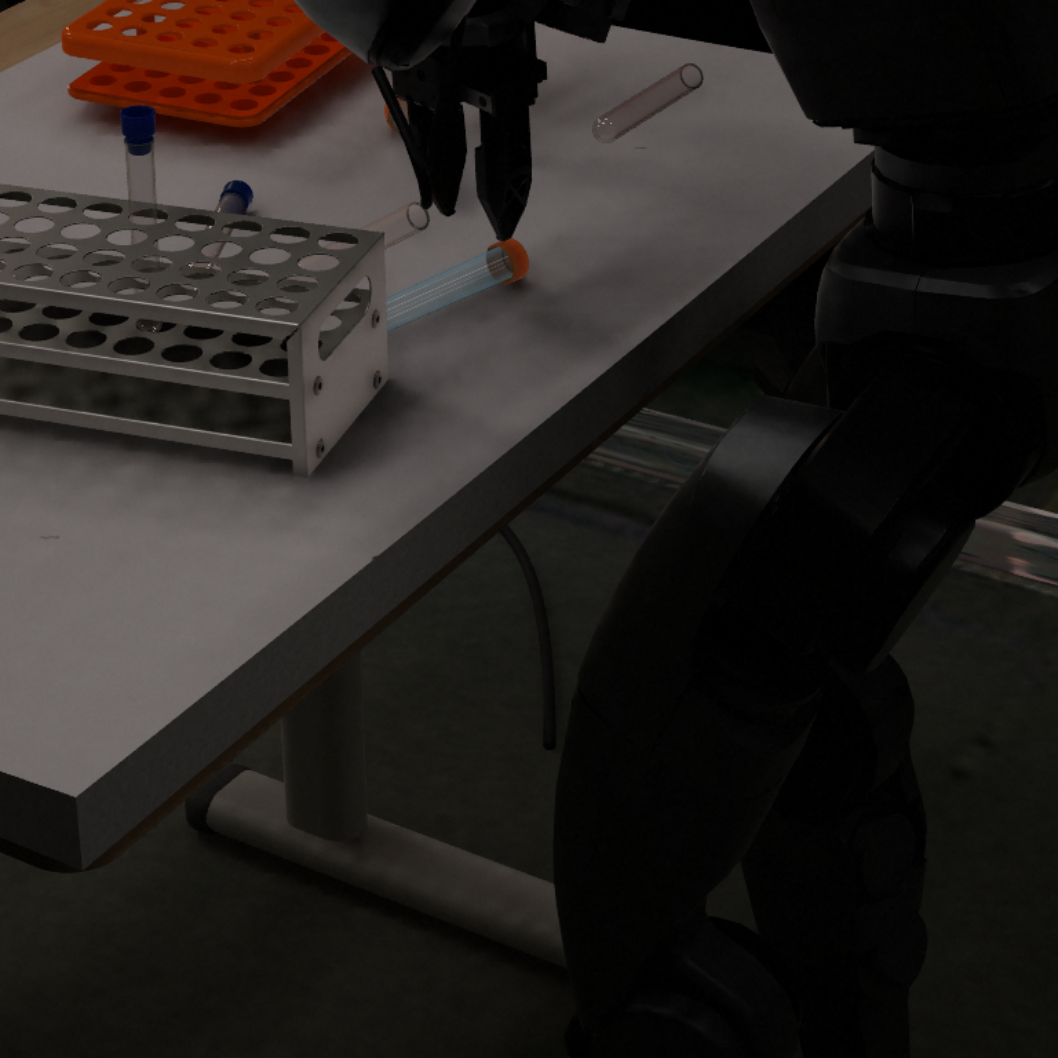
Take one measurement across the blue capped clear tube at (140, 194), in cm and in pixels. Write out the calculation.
Physical span ~ 3.8 cm
Endpoints: (139, 144), (142, 224)
Apparent span = sqrt((142 - 139)**2 + (224 - 144)**2) = 80 px
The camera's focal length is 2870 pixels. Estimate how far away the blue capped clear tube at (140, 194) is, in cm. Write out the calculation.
Depth = focal length * physical span / apparent span = 2870 * 3.8 / 80 = 136.3 cm
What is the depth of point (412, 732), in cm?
226.6
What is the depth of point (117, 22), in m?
1.595
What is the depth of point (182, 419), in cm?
126.2
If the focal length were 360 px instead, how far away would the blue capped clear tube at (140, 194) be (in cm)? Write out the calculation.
Depth = focal length * physical span / apparent span = 360 * 3.8 / 80 = 17.1 cm
